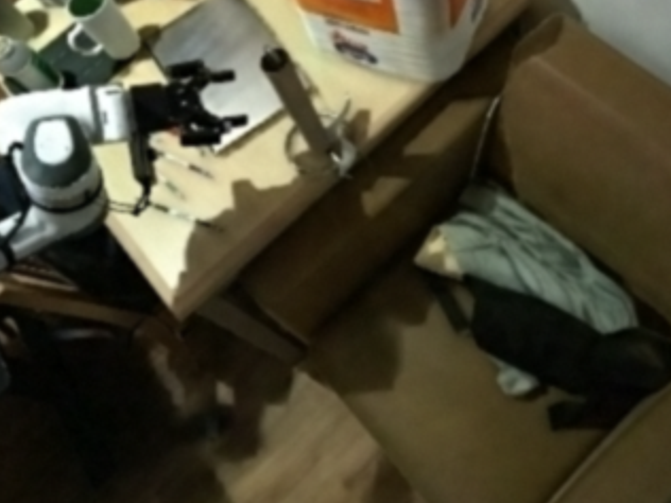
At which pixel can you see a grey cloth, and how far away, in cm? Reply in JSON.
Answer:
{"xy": [504, 230], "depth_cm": 133.6}

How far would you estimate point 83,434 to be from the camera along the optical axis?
6.306ft

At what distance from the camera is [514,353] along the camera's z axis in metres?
1.300

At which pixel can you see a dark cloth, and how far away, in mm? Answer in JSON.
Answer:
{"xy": [650, 361], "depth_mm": 1174}

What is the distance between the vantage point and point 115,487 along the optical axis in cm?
194.8

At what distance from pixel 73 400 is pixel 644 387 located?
1491mm

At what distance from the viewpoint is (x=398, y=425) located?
1.368 meters

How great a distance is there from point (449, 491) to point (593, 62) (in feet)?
2.709

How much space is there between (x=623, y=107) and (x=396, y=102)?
40.6cm

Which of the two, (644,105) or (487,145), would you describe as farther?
(487,145)

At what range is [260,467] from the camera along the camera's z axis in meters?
1.871

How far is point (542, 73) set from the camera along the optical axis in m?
1.131

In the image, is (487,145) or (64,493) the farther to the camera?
(64,493)

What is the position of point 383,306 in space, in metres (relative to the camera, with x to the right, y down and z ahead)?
(0.104, 0.111, 1.444)

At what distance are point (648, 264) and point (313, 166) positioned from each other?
2.150 ft

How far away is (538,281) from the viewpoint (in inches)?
50.90

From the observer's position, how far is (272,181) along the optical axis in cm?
125.2

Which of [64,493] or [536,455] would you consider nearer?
[536,455]

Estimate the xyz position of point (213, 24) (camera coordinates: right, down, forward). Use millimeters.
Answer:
(-256, -480, 1371)
